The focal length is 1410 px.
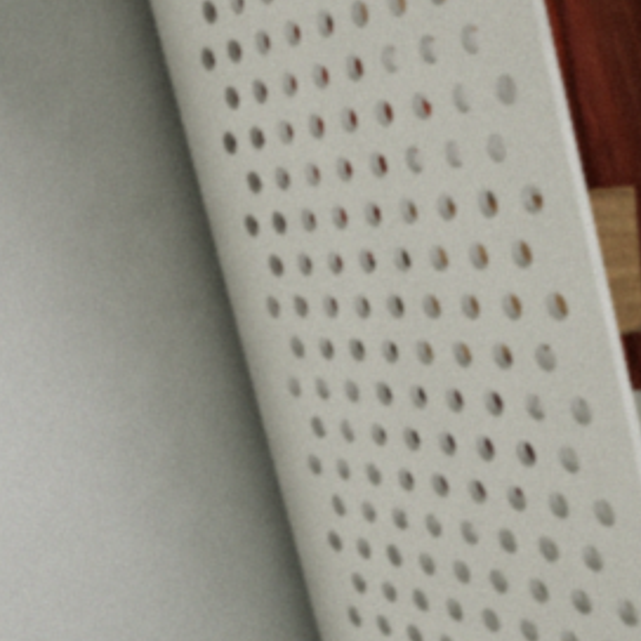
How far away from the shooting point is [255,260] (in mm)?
252

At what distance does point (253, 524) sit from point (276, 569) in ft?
0.03

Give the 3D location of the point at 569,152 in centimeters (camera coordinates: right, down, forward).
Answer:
(3.2, -2.1, 17.7)

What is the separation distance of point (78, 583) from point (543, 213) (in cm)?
11.2

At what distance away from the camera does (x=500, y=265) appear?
7.68 inches

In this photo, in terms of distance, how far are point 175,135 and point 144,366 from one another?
42mm

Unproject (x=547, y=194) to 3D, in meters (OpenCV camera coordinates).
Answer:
(0.030, -0.016, 0.183)

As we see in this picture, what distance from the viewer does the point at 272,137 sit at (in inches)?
9.24

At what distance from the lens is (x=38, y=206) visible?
0.24 meters

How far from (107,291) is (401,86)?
7.5 centimetres

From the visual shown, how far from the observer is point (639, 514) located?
18.7 cm

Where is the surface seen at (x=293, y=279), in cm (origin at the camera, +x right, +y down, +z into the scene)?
(-0.5, -0.7, 24.3)

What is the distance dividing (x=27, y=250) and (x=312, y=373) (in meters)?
0.05

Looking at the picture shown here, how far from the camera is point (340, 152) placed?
0.719 feet

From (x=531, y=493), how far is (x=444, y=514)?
0.080ft

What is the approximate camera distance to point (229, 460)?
26.5cm

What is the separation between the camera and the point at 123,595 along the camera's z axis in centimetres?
25.3

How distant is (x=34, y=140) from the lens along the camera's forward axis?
0.800 feet
